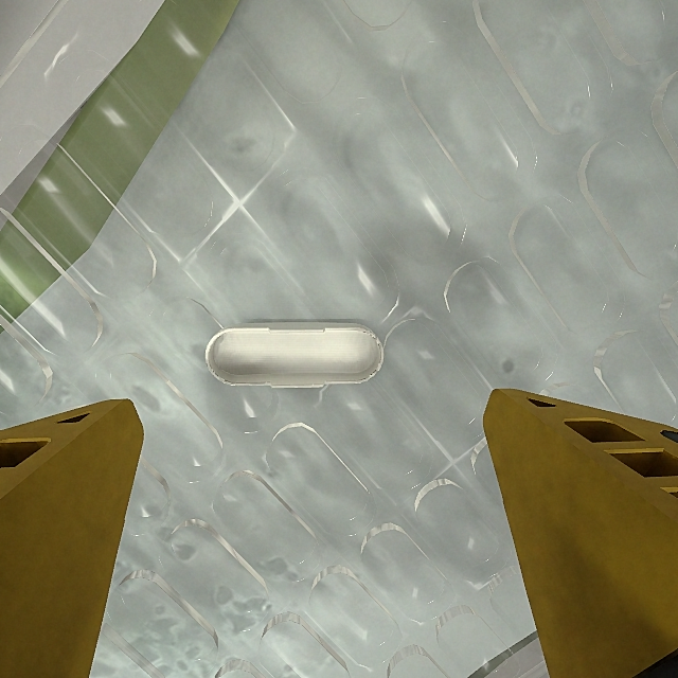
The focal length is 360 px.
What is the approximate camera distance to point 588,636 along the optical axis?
6.2 centimetres

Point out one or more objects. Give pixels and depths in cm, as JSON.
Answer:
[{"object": "white shell", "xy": [287, 351], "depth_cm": 14.8}]

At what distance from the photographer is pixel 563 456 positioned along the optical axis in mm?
69

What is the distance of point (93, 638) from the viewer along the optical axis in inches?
2.83

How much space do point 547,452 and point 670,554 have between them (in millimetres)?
27

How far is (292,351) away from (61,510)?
0.306ft

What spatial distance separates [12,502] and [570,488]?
9.2cm

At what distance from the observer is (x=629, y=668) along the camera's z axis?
54mm

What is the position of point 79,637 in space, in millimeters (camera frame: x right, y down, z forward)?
(-49, 56, 68)

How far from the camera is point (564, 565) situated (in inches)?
2.69

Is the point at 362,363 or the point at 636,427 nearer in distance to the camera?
the point at 636,427

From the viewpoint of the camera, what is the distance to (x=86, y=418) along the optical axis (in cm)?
7.7

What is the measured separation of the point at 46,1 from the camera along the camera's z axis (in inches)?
5.46

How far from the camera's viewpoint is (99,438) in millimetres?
76

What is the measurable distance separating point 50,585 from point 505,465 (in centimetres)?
9.6

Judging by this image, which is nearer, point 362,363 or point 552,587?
point 552,587

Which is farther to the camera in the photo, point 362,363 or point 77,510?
point 362,363

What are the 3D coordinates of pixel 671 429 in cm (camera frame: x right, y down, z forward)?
(6.6, 1.8, 7.1)
